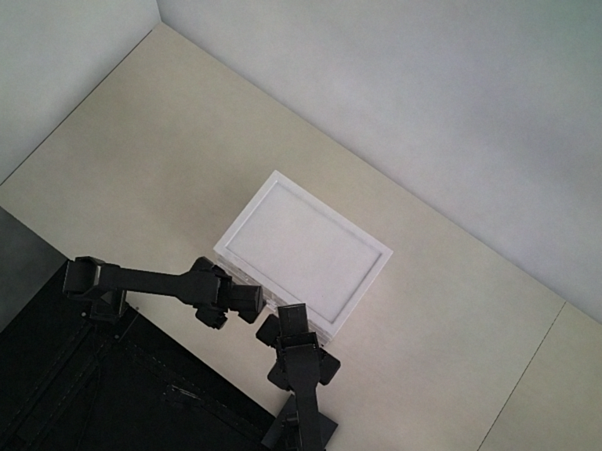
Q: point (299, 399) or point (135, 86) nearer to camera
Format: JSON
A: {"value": "point (299, 399)"}
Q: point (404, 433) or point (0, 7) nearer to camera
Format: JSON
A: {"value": "point (0, 7)"}
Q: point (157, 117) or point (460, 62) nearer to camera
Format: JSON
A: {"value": "point (460, 62)"}
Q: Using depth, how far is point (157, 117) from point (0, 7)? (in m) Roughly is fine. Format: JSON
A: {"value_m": 0.6}
